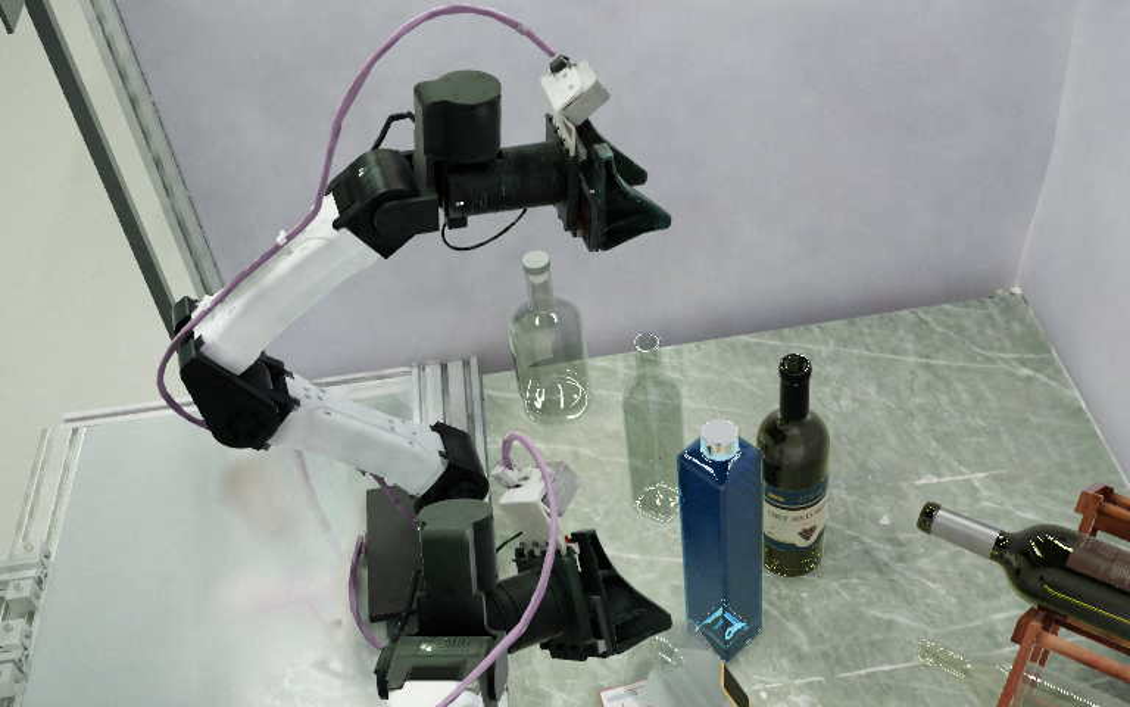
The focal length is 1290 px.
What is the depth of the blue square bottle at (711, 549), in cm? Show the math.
Physical size ≈ 7.9 cm
Edges: (681, 549), (763, 549)
Apparent size = 763 - 681 = 82 px
Depth = focal length × physical size / apparent size = 1290 × 7.9 / 82 = 124.3 cm
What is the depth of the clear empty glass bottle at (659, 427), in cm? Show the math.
Physical size ≈ 6.5 cm
Edges: (623, 431), (683, 426)
Apparent size = √((683 - 623)² + (431 - 426)²) = 60 px
Depth = focal length × physical size / apparent size = 1290 × 6.5 / 60 = 139.8 cm
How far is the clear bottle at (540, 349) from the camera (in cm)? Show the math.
Physical size ≈ 8.7 cm
Edges: (512, 354), (585, 342)
Apparent size = √((585 - 512)² + (354 - 342)²) = 74 px
Depth = focal length × physical size / apparent size = 1290 × 8.7 / 74 = 151.7 cm
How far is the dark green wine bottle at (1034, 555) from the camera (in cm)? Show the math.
Physical size ≈ 6.8 cm
Edges: (1018, 596), (1048, 522)
Apparent size = √((1048 - 1018)² + (596 - 522)²) = 80 px
Depth = focal length × physical size / apparent size = 1290 × 6.8 / 80 = 109.7 cm
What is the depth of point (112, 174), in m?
1.574
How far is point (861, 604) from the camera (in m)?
1.363
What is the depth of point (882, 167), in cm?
155.5
